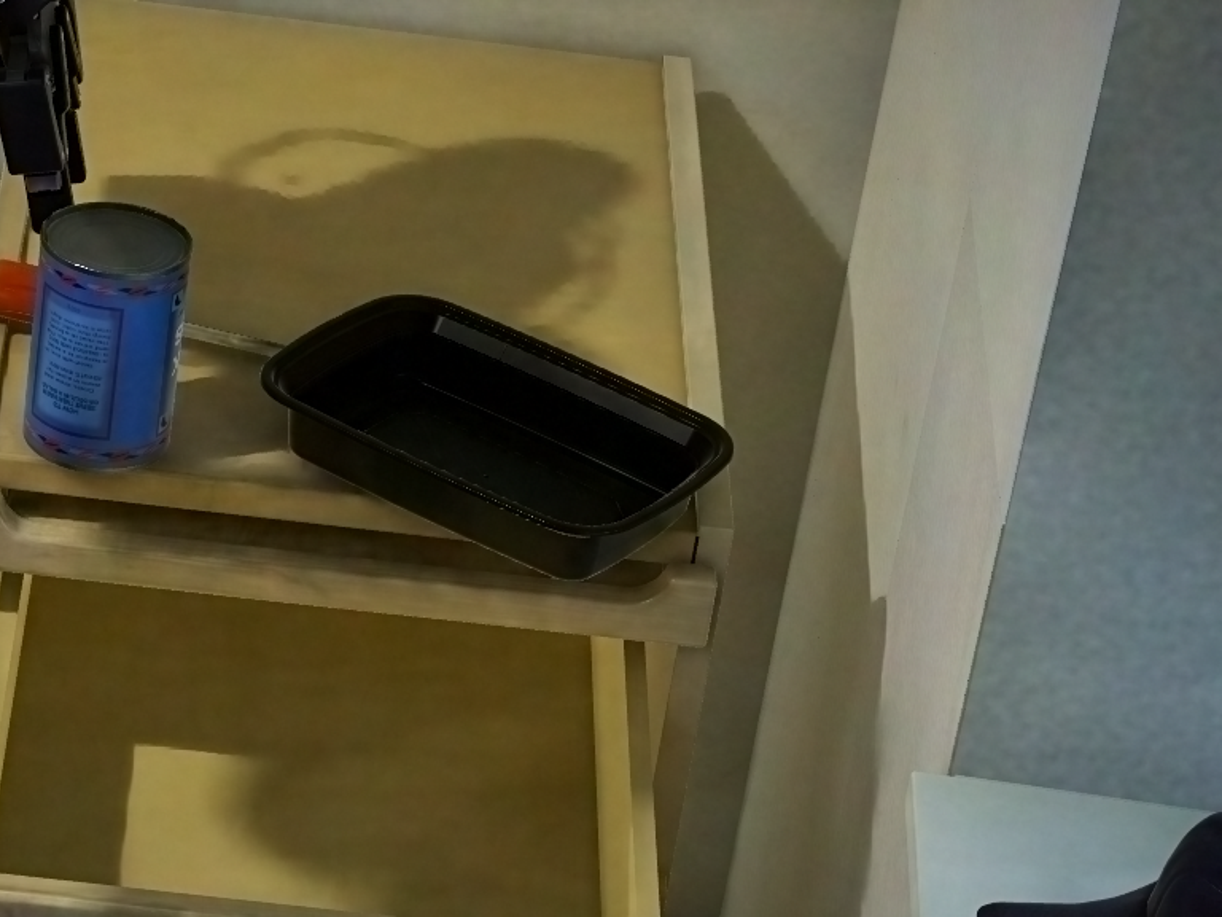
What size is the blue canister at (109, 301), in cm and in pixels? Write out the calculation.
Actual size ≈ 13.5 cm
Edges: (91, 472), (121, 202)
Apparent size = √((121 - 91)² + (472 - 202)²) = 272 px
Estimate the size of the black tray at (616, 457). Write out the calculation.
Actual size ≈ 21.7 cm
Edges: (291, 342), (678, 518)
Apparent size = √((678 - 291)² + (518 - 342)²) = 425 px
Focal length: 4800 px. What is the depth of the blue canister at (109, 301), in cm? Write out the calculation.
Distance from the camera = focal length × actual size / apparent size = 4800 × 13.5 / 272 = 238.2 cm
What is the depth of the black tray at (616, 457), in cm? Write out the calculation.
Distance from the camera = focal length × actual size / apparent size = 4800 × 21.7 / 425 = 245.1 cm
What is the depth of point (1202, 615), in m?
2.109
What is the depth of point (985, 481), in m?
2.170
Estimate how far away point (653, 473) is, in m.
2.422
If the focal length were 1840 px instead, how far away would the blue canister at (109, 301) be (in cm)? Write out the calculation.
Distance from the camera = focal length × actual size / apparent size = 1840 × 13.5 / 272 = 91.3 cm
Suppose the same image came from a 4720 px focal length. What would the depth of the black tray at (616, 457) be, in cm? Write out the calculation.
Distance from the camera = focal length × actual size / apparent size = 4720 × 21.7 / 425 = 241.0 cm
